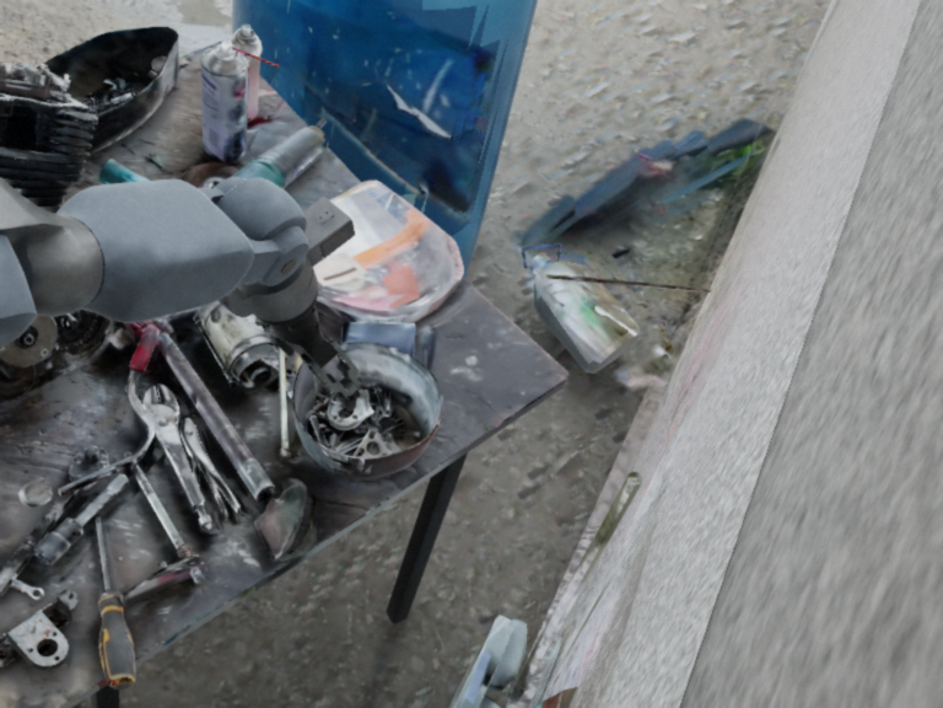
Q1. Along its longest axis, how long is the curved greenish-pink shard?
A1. Looks like 0.08 meters.

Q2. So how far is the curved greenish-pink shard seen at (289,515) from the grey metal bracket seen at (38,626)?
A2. Best guess: 0.30 meters.

